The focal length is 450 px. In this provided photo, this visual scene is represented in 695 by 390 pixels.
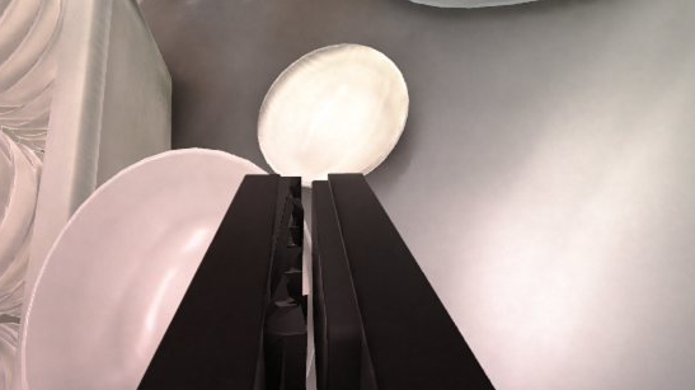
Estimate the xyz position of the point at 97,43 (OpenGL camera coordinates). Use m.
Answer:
(-0.098, 0.059, -0.170)

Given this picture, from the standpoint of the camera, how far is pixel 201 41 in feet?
0.964

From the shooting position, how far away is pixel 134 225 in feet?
0.384

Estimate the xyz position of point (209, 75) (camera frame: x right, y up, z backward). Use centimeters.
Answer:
(-8.9, 7.6, -28.1)

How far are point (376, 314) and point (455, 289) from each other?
0.530 ft

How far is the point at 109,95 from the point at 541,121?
0.194 metres

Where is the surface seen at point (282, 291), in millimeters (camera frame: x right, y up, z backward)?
(-6, -10, -44)

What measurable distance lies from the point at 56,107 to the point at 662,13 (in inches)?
9.98

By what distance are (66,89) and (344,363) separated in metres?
0.166

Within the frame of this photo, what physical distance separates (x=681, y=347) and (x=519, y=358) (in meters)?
0.054

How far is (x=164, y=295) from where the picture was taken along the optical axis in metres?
0.120

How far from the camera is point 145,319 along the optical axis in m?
0.118

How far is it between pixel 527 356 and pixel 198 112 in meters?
0.220

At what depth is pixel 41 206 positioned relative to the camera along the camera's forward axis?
0.469 feet

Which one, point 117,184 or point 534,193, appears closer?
point 117,184

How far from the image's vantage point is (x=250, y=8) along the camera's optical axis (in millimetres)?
289

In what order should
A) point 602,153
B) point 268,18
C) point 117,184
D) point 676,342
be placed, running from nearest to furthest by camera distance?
point 117,184, point 676,342, point 602,153, point 268,18

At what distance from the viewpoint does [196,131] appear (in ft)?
0.882

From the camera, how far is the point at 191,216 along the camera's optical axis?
12.0cm

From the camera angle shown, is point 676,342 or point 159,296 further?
point 676,342

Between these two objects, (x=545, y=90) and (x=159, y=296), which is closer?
(x=159, y=296)

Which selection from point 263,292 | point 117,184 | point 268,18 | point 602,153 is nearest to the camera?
point 263,292

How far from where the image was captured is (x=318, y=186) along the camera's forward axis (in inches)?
3.04
